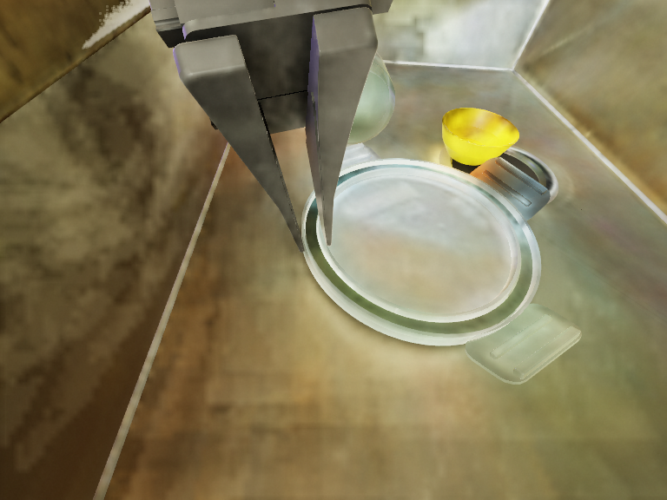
- Which of the point at (x=539, y=239) and the round lid at (x=427, y=263) is at the greater distance from the camera?
- The point at (x=539, y=239)
- Which of the small yellow bowl at (x=462, y=142) and the point at (x=470, y=371) is at the greater distance from the camera?
- The small yellow bowl at (x=462, y=142)
- Which of the point at (x=567, y=59) and the point at (x=36, y=411) is at the greater distance from the camera?
- The point at (x=567, y=59)
- Which of the point at (x=6, y=191) and the point at (x=300, y=59) is at the greater distance from the camera?
- The point at (x=300, y=59)
- For this image, determine the depth of the point at (x=243, y=485). Use m.
- About 0.122 meters
- What distance is there between the round lid at (x=427, y=263) and the small yellow bowl at (x=462, y=142) (m)?
- About 0.131 meters
- Taking depth into account, what's the distance between the point at (x=36, y=411) and the point at (x=539, y=239) (m)?
- About 0.289 meters
- How far is the point at (x=6, y=191) away from the point at (x=470, y=371) (m)?
- About 0.199 meters
